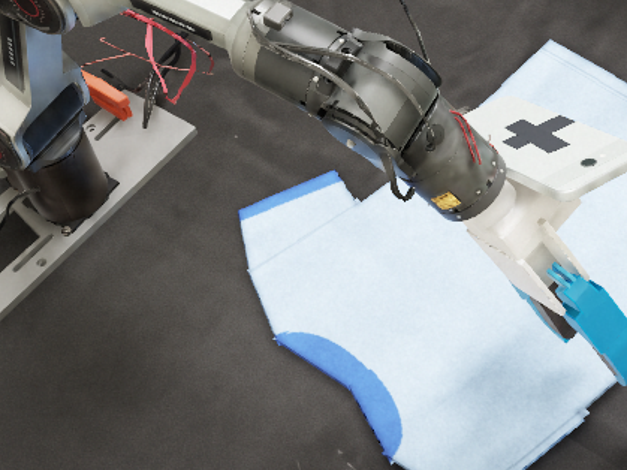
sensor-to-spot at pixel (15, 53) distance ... 103.4cm
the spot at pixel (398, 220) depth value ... 118.5cm
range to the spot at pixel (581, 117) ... 121.7cm
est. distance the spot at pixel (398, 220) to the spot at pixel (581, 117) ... 20.2cm
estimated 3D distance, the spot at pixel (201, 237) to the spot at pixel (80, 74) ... 18.7cm
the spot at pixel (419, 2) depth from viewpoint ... 134.8cm
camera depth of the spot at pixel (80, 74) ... 115.3cm
